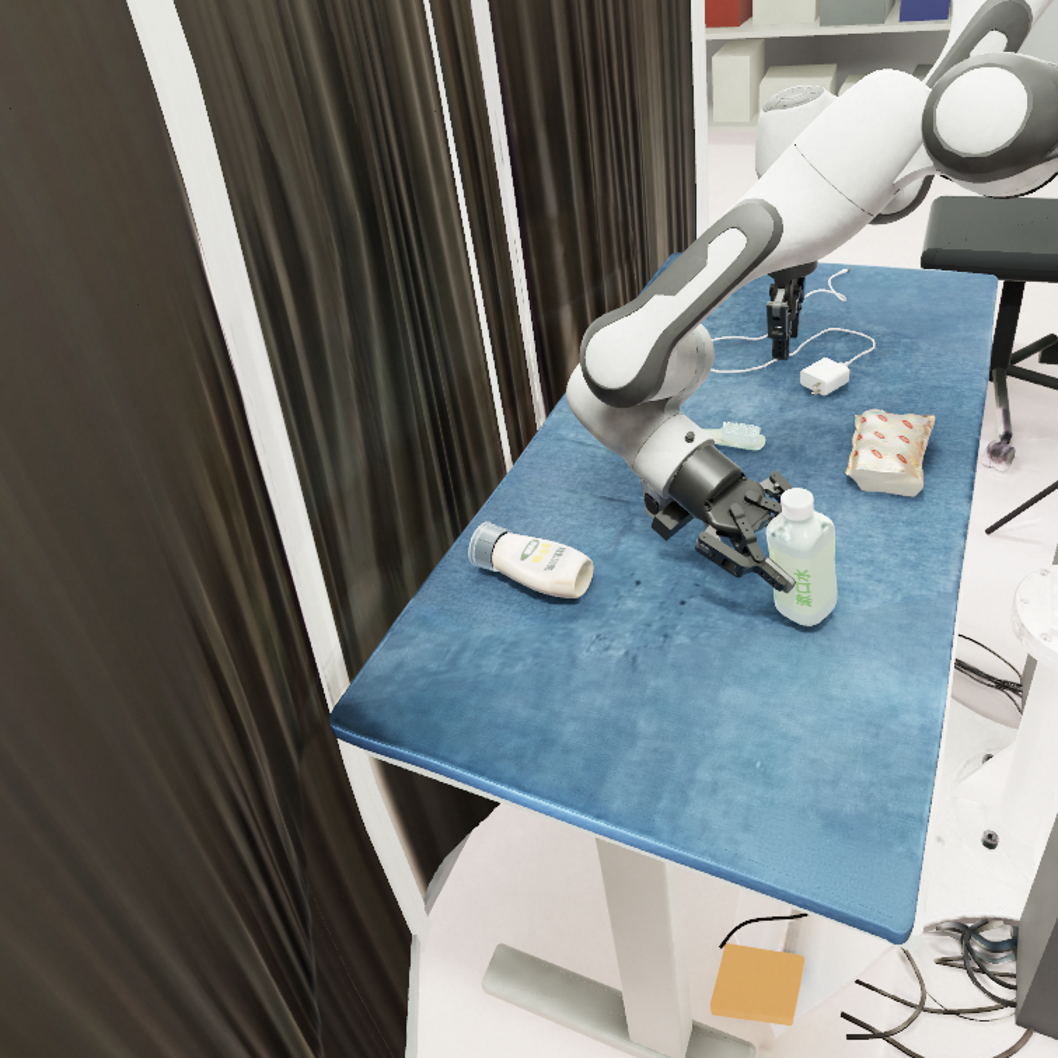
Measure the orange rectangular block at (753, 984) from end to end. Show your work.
Real size: about 11.6 cm
Edges: (716, 978), (798, 992)
Apparent size = sqrt((798 - 716)^2 + (992 - 978)^2) = 83 px
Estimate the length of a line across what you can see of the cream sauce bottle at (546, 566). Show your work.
Real size: about 12.4 cm
Edges: (492, 548), (590, 581)
Apparent size = sqrt((590 - 492)^2 + (581 - 548)^2) = 103 px
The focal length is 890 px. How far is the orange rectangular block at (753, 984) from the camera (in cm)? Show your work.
Depth = focal length * real size / apparent size = 890 * 11.6 / 83 = 124.4 cm
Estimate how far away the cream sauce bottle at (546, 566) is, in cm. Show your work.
Depth = focal length * real size / apparent size = 890 * 12.4 / 103 = 107.1 cm
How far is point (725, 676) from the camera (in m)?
0.94
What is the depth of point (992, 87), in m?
0.71
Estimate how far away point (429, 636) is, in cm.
103.3
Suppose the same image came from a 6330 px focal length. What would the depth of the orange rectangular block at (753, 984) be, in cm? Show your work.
Depth = focal length * real size / apparent size = 6330 * 11.6 / 83 = 884.7 cm
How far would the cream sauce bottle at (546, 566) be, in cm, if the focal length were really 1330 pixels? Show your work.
Depth = focal length * real size / apparent size = 1330 * 12.4 / 103 = 160.1 cm
